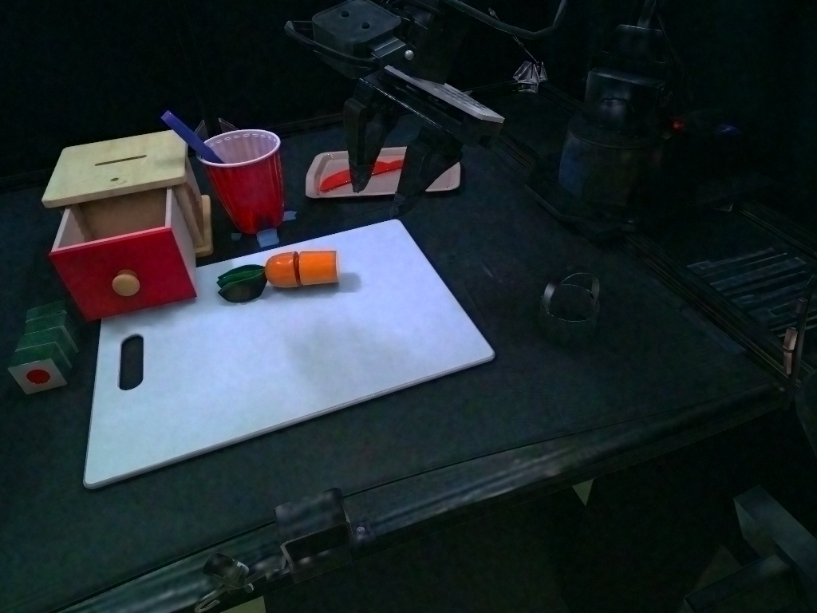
wondering how long the round metal cookie cutter is
It's 0.081 m long.
will need to grip the round metal cookie cutter, how wide is it
The round metal cookie cutter: about 0.056 m.
Please determine how far apart the round metal cookie cutter seen at (547, 323) and the wooden box seen at (120, 218) are.
My estimate is 0.506 m.
